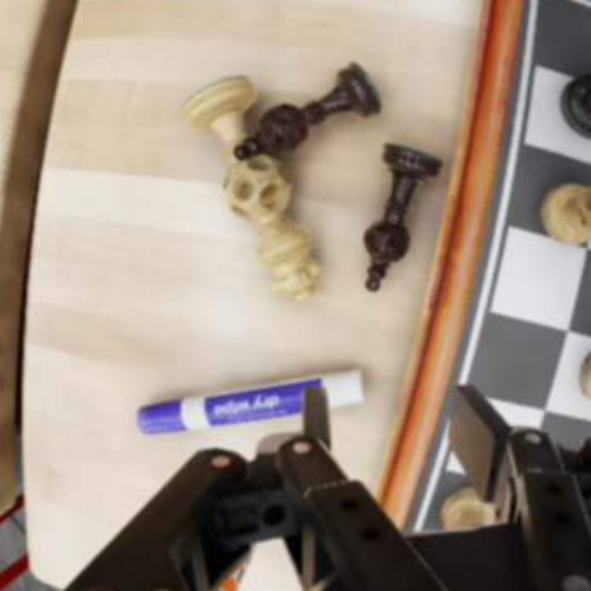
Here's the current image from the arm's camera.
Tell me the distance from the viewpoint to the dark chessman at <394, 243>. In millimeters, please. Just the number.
231

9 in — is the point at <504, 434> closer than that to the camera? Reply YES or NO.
YES

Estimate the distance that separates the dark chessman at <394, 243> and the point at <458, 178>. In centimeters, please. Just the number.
4.4

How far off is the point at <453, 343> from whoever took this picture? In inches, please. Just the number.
9.1

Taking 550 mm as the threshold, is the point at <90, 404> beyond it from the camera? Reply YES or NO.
NO

